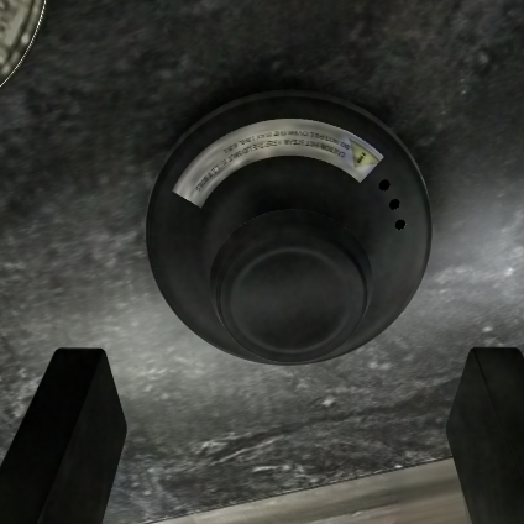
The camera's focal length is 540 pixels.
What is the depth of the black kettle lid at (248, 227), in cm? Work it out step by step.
Physical size ≈ 7.7 cm
Opposite edges: (145, 227), (432, 227)
Apparent size = 432 - 145 = 287 px
Depth = focal length * physical size / apparent size = 540 * 7.7 / 287 = 14.5 cm
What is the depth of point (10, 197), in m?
0.159
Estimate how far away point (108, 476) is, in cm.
8.4
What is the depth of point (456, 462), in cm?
8.8
